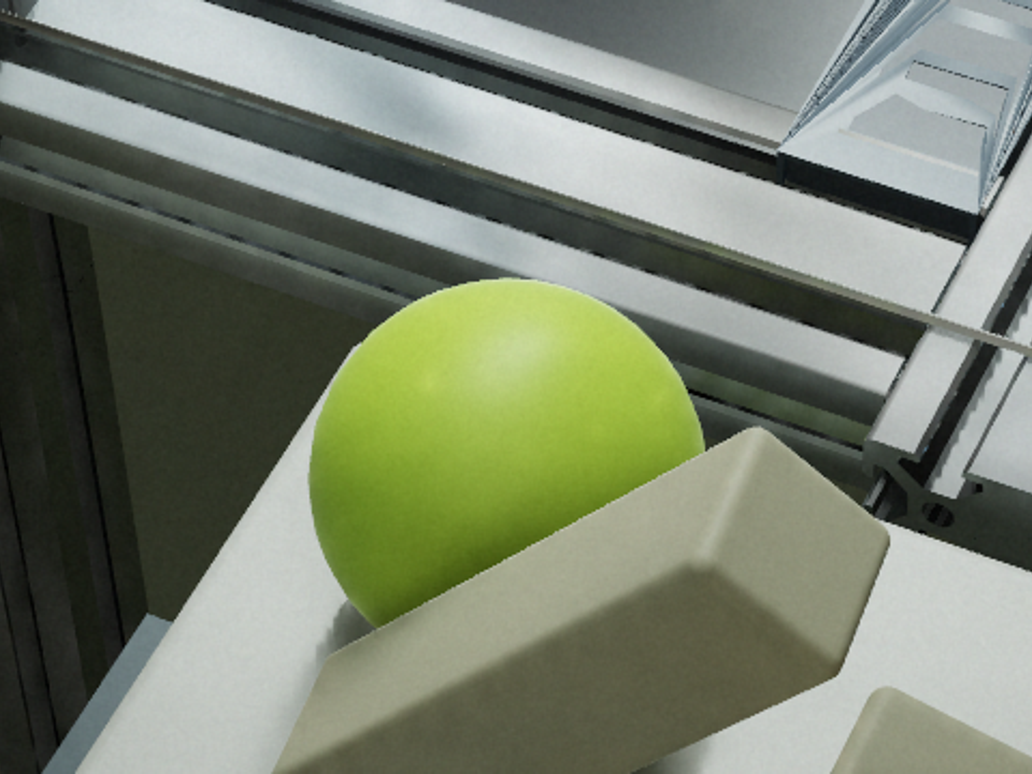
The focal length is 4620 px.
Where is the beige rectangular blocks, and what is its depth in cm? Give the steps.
Location: (624, 684)
Opposite edges: (524, 550), (642, 767)
Apparent size = √((642 - 524)² + (767 - 550)²) = 247 px
Actual size ≈ 4.1 cm
Distance from the camera = focal length × actual size / apparent size = 4620 × 4.1 / 247 = 76.7 cm
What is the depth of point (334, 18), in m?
0.908
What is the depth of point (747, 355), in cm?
84.8
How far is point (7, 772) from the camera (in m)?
1.091
